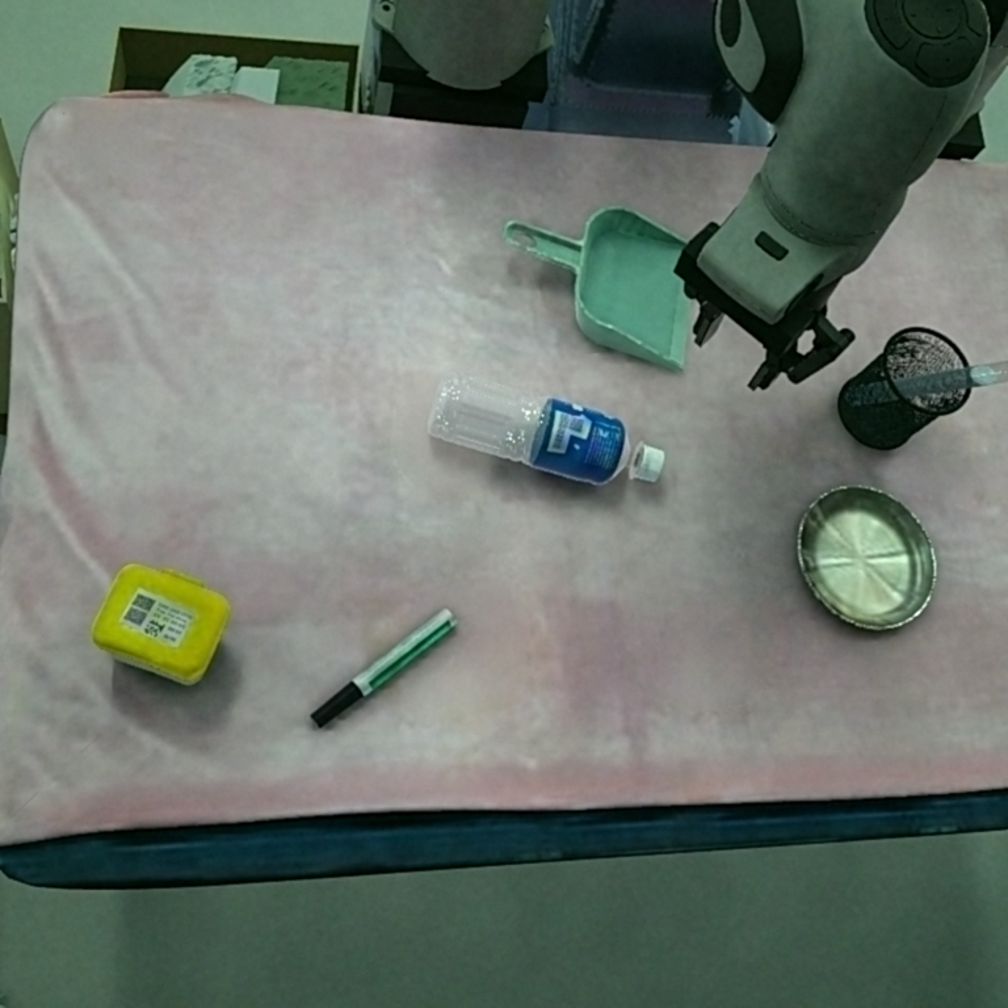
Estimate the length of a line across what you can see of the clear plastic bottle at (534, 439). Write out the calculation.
True size ≈ 6.2 cm
Edge pixels: (527, 464), (547, 396)
Size in the image = √((547 − 527)² + (464 − 396)²) = 71 px
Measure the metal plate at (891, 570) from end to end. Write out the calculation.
True size ≈ 14.0 cm
Edge pixels: (812, 503), (921, 612)
Size in the image = √((921 − 812)² + (612 − 503)²) = 154 px
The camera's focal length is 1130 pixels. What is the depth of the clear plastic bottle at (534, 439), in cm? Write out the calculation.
Depth = focal length × true size ÷ size in the image = 1130 × 6.2 ÷ 71 = 98.7 cm
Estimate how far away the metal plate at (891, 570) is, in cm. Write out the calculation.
Depth = focal length × true size ÷ size in the image = 1130 × 14.0 ÷ 154 = 102.7 cm
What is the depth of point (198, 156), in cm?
106.2
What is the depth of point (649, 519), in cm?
103.5
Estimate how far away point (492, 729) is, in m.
0.933
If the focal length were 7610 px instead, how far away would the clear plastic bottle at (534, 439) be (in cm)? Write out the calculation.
Depth = focal length × true size ÷ size in the image = 7610 × 6.2 ÷ 71 = 664.5 cm
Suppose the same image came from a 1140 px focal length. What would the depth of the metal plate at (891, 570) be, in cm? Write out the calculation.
Depth = focal length × true size ÷ size in the image = 1140 × 14.0 ÷ 154 = 103.6 cm
